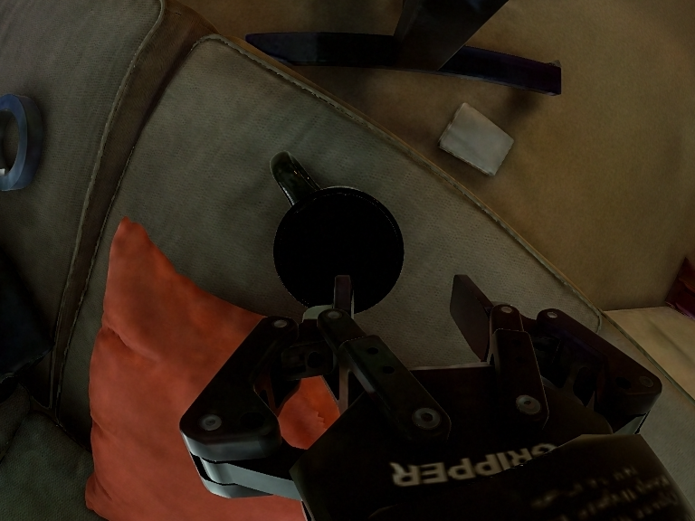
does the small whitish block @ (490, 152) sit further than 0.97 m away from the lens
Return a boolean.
false
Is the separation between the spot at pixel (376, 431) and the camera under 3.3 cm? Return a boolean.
false
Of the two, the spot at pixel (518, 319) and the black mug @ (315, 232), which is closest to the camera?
the spot at pixel (518, 319)
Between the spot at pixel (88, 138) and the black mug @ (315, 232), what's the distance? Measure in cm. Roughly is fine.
25 cm
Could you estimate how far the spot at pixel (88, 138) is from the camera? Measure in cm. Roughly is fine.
26 cm
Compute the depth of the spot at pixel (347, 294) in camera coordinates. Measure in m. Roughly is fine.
0.14 m
